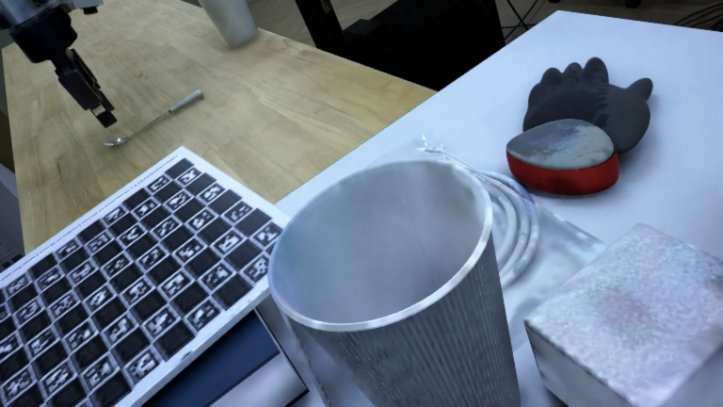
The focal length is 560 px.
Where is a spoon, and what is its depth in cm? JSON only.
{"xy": [198, 92], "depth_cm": 92.6}
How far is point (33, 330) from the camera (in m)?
0.35
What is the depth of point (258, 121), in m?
0.79
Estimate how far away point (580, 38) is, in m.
0.56
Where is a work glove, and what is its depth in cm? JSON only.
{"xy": [603, 122], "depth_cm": 40.2}
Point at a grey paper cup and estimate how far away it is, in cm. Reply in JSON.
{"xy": [409, 304], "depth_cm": 31.2}
